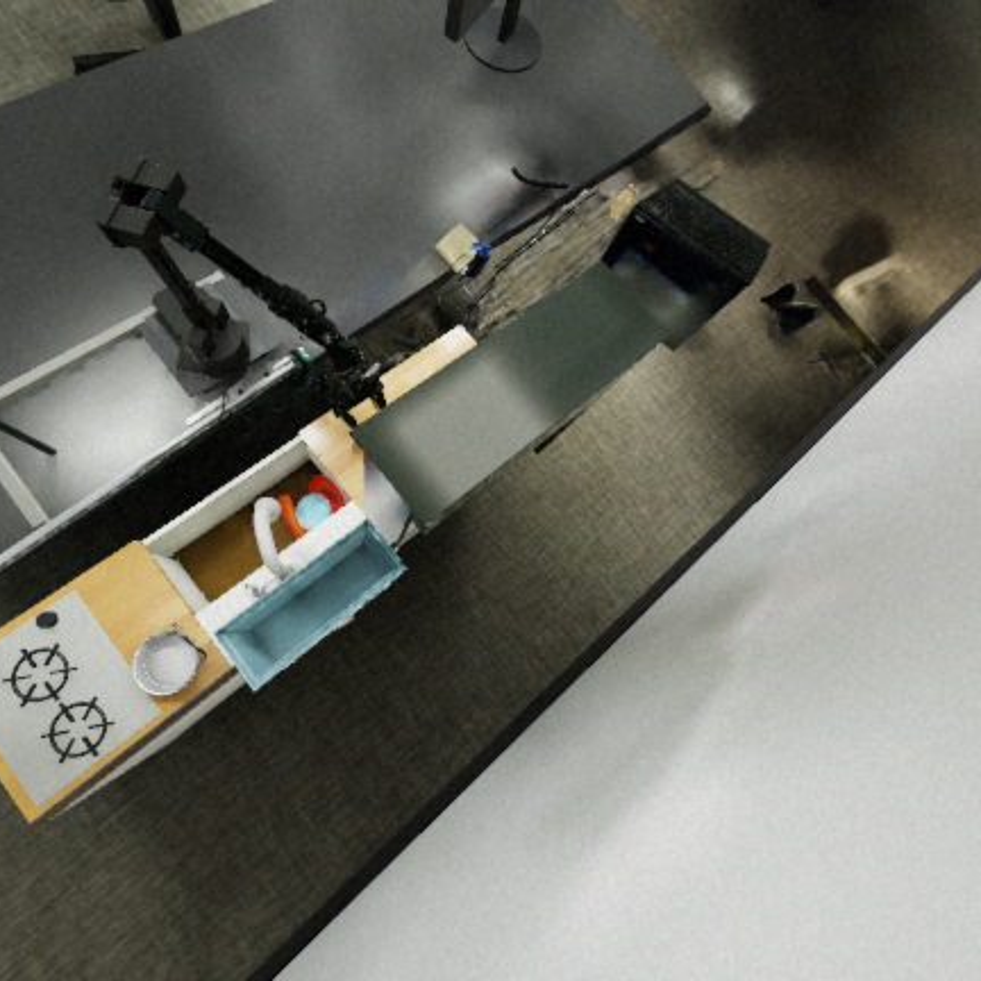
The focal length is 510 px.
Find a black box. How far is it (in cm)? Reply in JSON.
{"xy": [727, 246], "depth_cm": 144.5}
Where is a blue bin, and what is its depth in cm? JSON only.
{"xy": [300, 607], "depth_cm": 81.8}
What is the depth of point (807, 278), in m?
1.975
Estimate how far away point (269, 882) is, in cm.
124.0
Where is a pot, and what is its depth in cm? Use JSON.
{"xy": [151, 671], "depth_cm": 81.0}
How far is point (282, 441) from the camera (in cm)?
149.5
